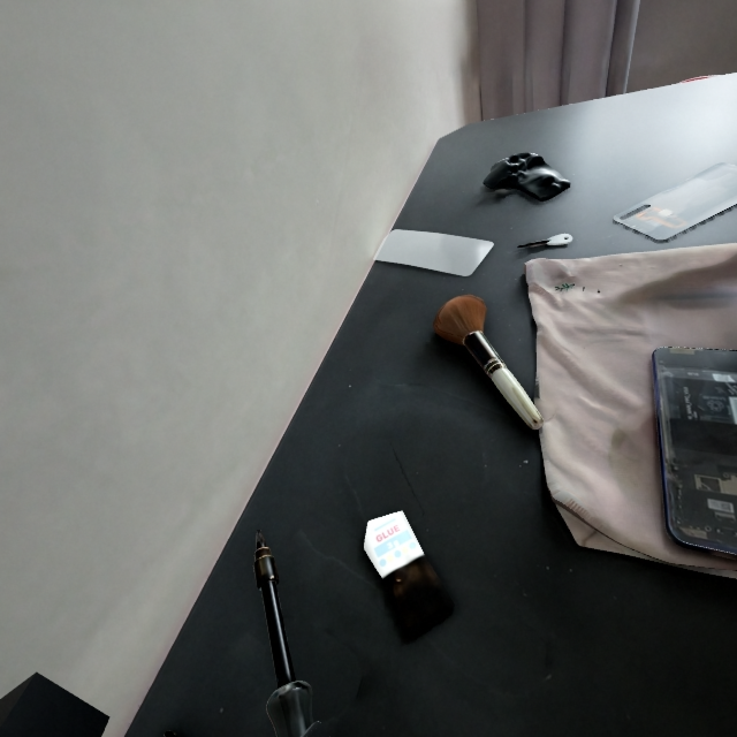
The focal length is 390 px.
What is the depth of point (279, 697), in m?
0.19
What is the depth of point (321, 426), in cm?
38.1
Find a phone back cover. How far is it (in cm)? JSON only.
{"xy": [721, 188], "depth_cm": 43.9}
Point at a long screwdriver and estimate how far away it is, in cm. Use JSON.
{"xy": [296, 701], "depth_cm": 18.9}
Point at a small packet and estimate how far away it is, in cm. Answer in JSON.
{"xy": [409, 589], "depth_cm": 26.3}
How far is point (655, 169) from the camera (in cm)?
50.0
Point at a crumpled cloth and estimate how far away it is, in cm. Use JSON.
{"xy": [517, 171], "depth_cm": 56.1}
